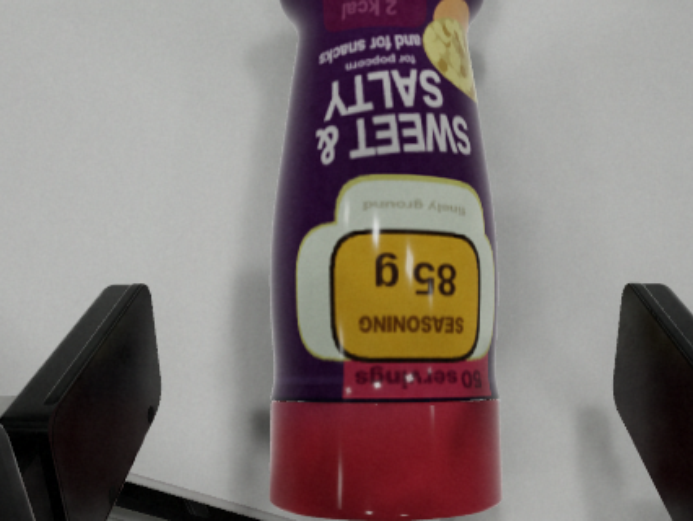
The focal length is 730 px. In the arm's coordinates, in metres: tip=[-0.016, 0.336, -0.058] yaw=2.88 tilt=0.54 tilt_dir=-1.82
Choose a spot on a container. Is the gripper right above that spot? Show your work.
Container: at (373, 262)
Going straight down, the gripper lands at: (385, 320)
Gap right in the picture: about -0.003 m
Gap up in the picture: about 0.011 m
Picture right, in the arm's axes = (cos(yaw), sin(yaw)) = (cos(2.88), sin(2.88)) = (-0.966, 0.259)
Picture up, in the arm's axes = (-sin(yaw), cos(yaw)) = (-0.259, -0.966)
Move = gap right * picture right + gap up * picture up = -0.003 * (-0.966, 0.259) + 0.011 * (-0.259, -0.966) = (0.000, -0.011) m
Goal = tip + move = (-0.016, 0.336) + (0.000, -0.011) = (-0.016, 0.325) m
Length of the move = sqrt(0.000^2 + (-0.011)^2) = 0.011 m
Lined up (within 0.02 m)? 0.011 < 0.02, so yes
